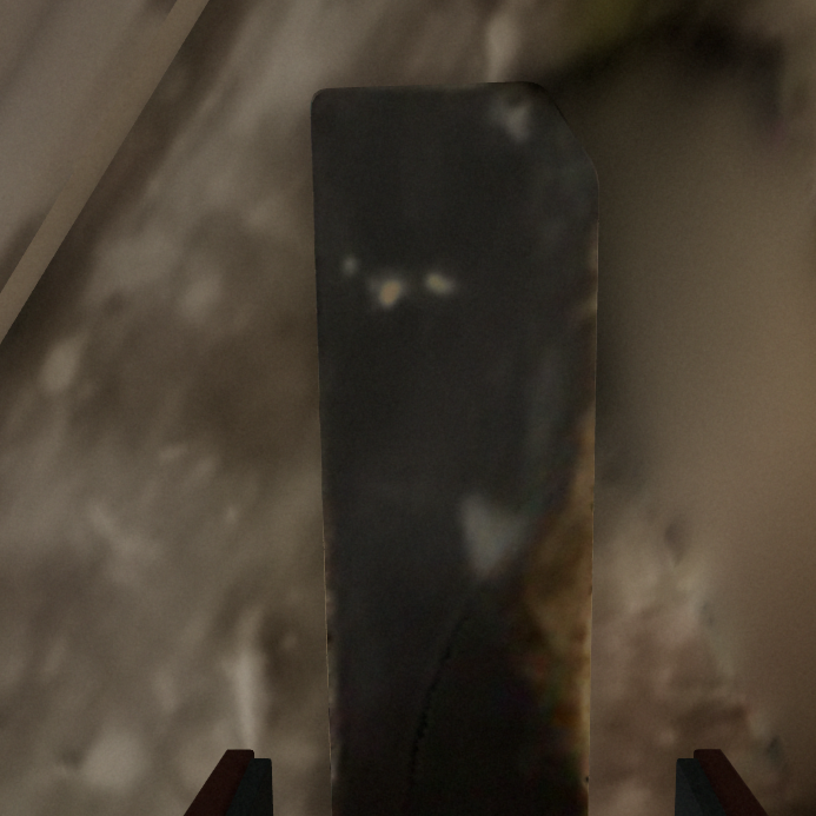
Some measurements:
What's the remaining forward stroke to the point at <19, 285>? No need to be exact.
-> 1 cm
What two moves in the plane at right angles to the fingers would put the TCP in line with the point at <19, 285>?
A) 7 cm to the right, then 8 cm up B) 7 cm to the left, then 8 cm up C) 7 cm to the right, then 8 cm down D) 7 cm to the left, then 8 cm down
-> B) 7 cm to the left, then 8 cm up
Still short of the point at <562, 702> after the jaws advance 3 cm straight ahead?
A) No B) Yes
-> A) No
Describe the move, relative to the hand, that would put the fingertips at the point at <333, 317>.
A) 2 cm to the left, then 8 cm up, then 1 cm forward B) 2 cm to the left, then 8 cm down, then 1 cm forward C) 2 cm to the right, then 8 cm up, then 1 cm forward D) 2 cm to the right, then 8 cm down, then 1 cm forward
-> A) 2 cm to the left, then 8 cm up, then 1 cm forward
Distance of the dark grey rectangular slab at <482, 793> from the lens?
A) 42 cm B) 16 cm C) 10 cm D) 26 cm
-> B) 16 cm
For alignment with the point at <562, 702>, would you move the gripper left or right?
A) right B) left
-> A) right
